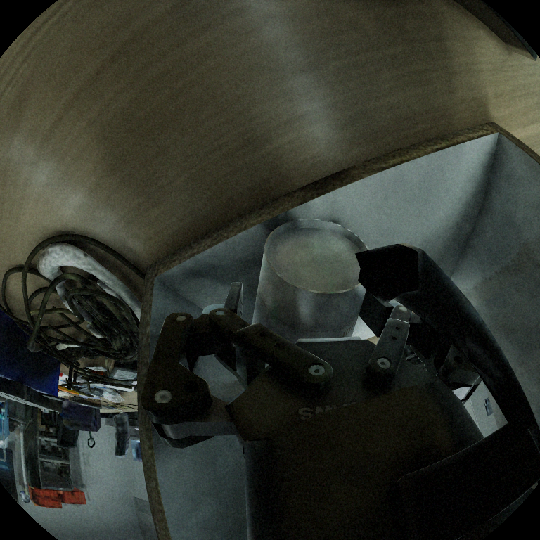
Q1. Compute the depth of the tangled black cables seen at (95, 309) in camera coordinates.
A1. around 6.4 inches

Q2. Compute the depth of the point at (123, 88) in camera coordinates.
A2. around 2.9 inches

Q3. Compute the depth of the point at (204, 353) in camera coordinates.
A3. around 4.3 inches

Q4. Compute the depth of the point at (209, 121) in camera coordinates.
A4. around 3.9 inches

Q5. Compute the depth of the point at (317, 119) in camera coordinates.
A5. around 4.3 inches

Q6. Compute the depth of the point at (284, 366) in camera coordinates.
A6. around 3.0 inches

